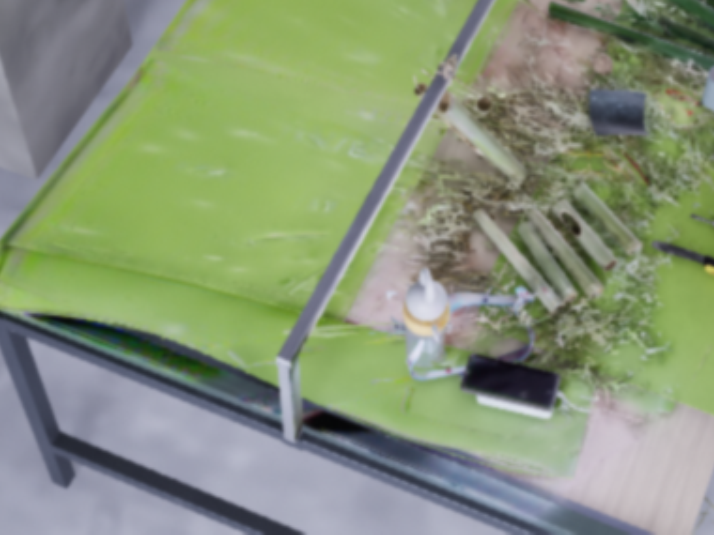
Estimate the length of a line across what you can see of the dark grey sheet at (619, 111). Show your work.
Real span ≈ 11.4 cm
Endpoints: (590, 113), (644, 111)
Span in the image = √((644 - 590)² + (113 - 111)²) = 54 px
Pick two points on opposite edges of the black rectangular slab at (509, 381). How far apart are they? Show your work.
Real span ≈ 17.4 cm
Endpoints: (464, 371), (557, 393)
Span in the image = √((557 - 464)² + (393 - 371)²) = 96 px
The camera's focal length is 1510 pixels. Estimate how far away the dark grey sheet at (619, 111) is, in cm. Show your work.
Distance from the camera = focal length × real span / span in the image = 1510 × 11.4 / 54 = 318.8 cm
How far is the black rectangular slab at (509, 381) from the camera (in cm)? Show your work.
Distance from the camera = focal length × real span / span in the image = 1510 × 17.4 / 96 = 273.7 cm
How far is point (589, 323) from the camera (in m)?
2.859
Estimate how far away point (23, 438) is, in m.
3.472
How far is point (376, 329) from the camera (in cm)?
282.7
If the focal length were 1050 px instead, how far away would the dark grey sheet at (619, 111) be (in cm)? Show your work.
Distance from the camera = focal length × real span / span in the image = 1050 × 11.4 / 54 = 221.7 cm
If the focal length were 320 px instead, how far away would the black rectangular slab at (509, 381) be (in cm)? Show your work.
Distance from the camera = focal length × real span / span in the image = 320 × 17.4 / 96 = 58.0 cm
